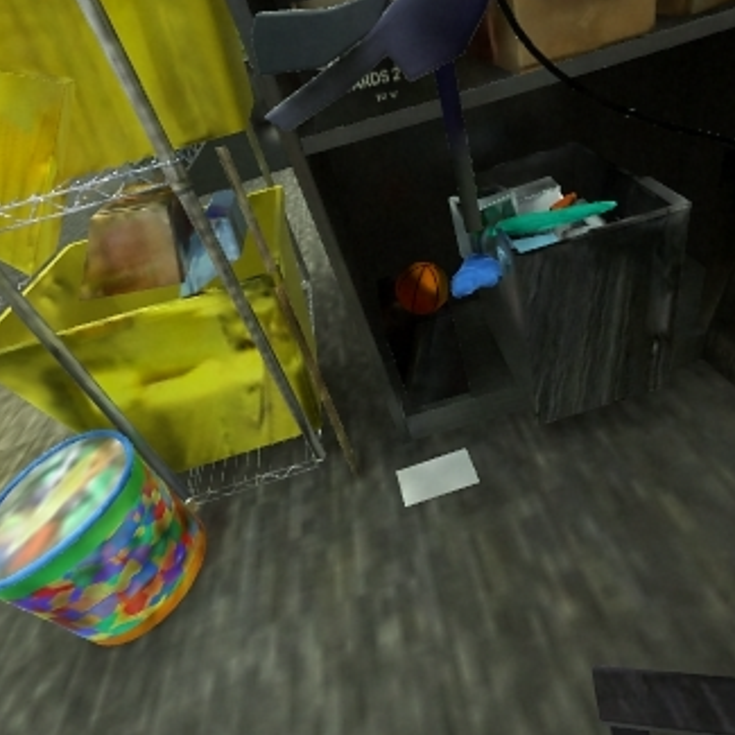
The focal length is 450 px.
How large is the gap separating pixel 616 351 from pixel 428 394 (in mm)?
406

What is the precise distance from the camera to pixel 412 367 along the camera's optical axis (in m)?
0.985

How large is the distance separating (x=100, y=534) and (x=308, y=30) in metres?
0.892

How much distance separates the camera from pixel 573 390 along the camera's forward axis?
878 mm

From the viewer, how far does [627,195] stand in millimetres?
776

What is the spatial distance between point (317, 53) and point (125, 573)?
3.163 feet

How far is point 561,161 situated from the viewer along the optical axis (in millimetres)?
941

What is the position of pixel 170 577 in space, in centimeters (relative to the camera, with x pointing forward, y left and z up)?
(101.6, 38.9, -40.2)

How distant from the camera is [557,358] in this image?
817mm

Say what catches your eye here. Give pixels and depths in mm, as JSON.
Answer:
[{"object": "orange ball", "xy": [417, 290], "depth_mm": 855}, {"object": "dark crate", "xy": [589, 301], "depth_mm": 737}]

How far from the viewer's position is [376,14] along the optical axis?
25.4 centimetres

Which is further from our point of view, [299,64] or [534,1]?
[534,1]

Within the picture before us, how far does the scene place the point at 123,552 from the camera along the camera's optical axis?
91.9 cm

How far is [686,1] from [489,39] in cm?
29.6

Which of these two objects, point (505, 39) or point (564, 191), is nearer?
point (505, 39)

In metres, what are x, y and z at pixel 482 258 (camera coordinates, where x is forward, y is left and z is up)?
(0.774, -0.209, 0.204)

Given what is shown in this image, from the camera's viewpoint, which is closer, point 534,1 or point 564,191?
point 534,1

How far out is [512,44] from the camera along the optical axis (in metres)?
0.577
